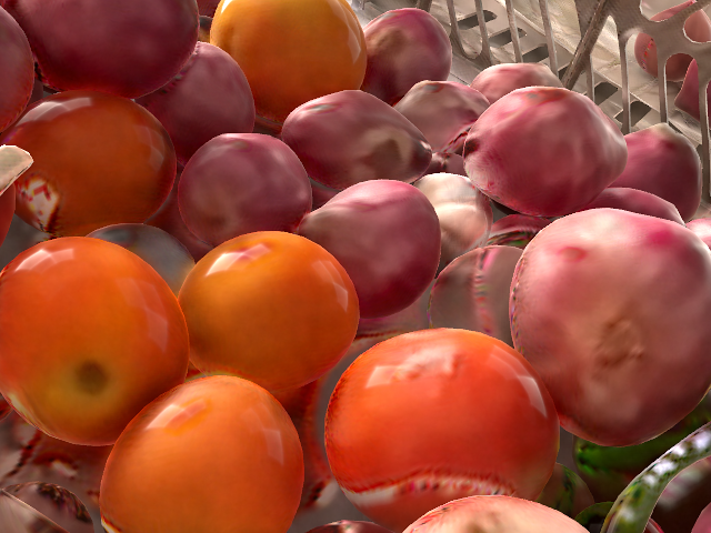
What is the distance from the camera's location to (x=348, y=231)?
18.1 centimetres

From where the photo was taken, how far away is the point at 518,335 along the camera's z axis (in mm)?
152

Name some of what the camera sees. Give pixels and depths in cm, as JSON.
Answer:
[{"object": "onion", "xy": [606, 313], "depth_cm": 13.5}, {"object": "tomato", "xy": [62, 301], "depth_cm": 13.0}]

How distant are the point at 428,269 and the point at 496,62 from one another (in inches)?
7.80

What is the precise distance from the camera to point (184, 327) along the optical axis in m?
0.150

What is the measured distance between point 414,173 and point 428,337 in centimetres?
9.7

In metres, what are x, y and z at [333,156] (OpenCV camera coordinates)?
(-0.007, -0.035, 0.218)

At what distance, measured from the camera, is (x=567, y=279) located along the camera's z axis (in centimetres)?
13.9

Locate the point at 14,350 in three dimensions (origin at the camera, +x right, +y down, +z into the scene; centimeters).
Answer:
(-6.2, 1.5, 12.8)

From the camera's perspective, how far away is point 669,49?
0.282 m

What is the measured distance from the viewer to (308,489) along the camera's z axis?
165 mm

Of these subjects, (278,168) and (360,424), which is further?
(278,168)

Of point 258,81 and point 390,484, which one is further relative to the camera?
point 258,81

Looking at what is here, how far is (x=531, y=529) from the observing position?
99 millimetres

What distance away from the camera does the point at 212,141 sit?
0.196 metres

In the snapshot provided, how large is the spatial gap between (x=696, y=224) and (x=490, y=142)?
0.092m

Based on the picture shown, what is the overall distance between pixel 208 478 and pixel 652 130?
22.1 centimetres

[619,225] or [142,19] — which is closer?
[619,225]
